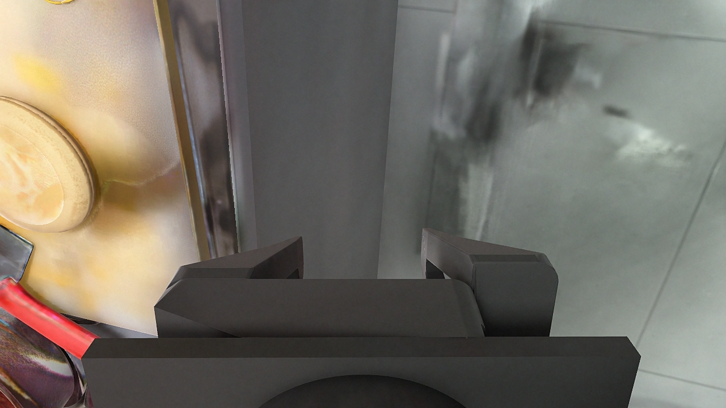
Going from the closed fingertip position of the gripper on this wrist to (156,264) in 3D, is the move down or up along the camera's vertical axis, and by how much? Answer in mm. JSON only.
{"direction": "down", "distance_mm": 34}

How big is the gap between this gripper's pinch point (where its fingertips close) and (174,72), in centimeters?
23.7

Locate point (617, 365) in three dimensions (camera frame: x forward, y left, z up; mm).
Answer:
(100, -47, -30)

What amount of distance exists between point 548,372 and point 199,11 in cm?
32.6

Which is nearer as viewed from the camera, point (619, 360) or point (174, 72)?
point (619, 360)

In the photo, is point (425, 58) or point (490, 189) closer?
point (425, 58)

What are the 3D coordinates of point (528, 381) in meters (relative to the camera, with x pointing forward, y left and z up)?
(0.102, -0.031, -0.033)

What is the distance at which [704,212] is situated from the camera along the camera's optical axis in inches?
43.97

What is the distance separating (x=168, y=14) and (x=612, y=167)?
99.9cm

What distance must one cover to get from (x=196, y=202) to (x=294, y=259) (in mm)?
268

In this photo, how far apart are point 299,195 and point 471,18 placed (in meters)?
0.57

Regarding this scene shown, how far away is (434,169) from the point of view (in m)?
1.23

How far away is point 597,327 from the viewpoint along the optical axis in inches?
52.32

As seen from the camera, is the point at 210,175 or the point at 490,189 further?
the point at 490,189

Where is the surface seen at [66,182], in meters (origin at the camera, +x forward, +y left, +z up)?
(0.410, 0.223, 0.016)

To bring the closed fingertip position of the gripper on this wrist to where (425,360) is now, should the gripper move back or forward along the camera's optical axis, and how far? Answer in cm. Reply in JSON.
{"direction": "back", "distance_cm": 10.6}

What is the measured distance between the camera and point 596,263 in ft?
4.08

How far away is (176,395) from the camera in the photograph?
103mm

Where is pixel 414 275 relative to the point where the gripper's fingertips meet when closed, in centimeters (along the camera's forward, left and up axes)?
(119.5, -13.4, -16.8)

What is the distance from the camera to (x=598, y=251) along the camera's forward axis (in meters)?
1.23

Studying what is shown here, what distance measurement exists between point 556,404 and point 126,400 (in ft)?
0.27

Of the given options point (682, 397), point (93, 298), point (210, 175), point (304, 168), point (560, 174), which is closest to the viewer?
point (210, 175)

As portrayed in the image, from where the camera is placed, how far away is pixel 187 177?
409 mm

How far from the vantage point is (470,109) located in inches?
44.92

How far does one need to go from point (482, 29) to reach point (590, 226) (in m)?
0.49

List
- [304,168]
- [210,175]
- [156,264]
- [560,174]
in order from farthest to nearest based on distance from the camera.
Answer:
[560,174] > [304,168] > [156,264] > [210,175]

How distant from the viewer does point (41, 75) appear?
1.299ft
